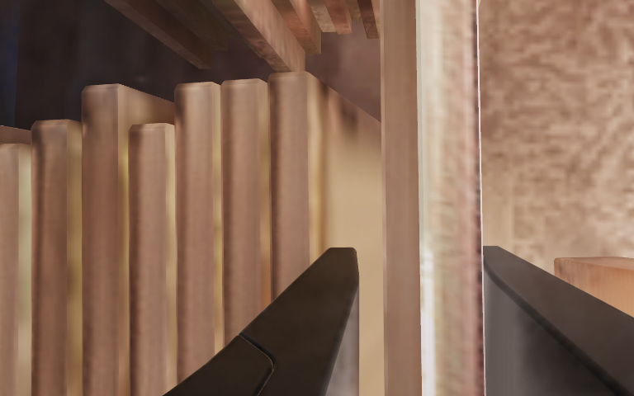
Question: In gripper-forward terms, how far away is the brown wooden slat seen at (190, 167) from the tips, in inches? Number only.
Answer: 0.7

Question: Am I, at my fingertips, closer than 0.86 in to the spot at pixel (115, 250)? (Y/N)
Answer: N

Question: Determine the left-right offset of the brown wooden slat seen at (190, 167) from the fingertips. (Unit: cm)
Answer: left 3.4

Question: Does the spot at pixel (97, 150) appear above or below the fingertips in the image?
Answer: above

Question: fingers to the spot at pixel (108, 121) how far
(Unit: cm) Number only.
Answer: 5.4

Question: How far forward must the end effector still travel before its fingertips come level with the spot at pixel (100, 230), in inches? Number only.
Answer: 0.5

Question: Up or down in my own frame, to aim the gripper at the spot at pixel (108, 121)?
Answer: up

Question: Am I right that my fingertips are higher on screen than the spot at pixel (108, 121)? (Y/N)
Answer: N

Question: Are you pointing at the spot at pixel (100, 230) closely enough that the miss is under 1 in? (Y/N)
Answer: N

